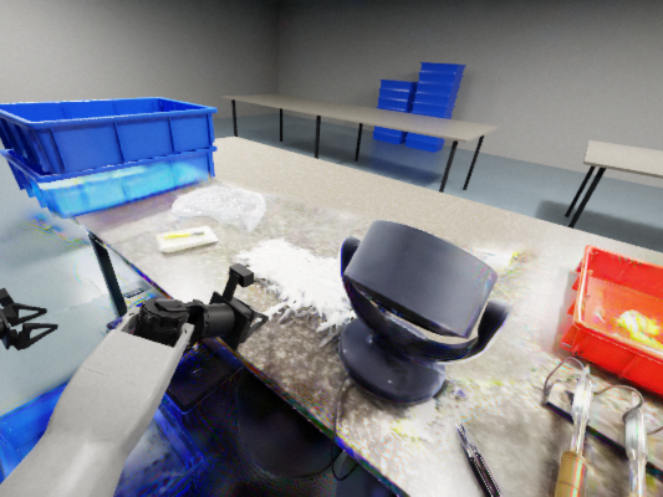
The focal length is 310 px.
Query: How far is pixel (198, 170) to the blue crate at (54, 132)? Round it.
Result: about 49 cm
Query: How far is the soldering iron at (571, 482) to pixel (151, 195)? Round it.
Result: about 132 cm
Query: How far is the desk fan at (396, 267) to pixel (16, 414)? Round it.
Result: about 138 cm
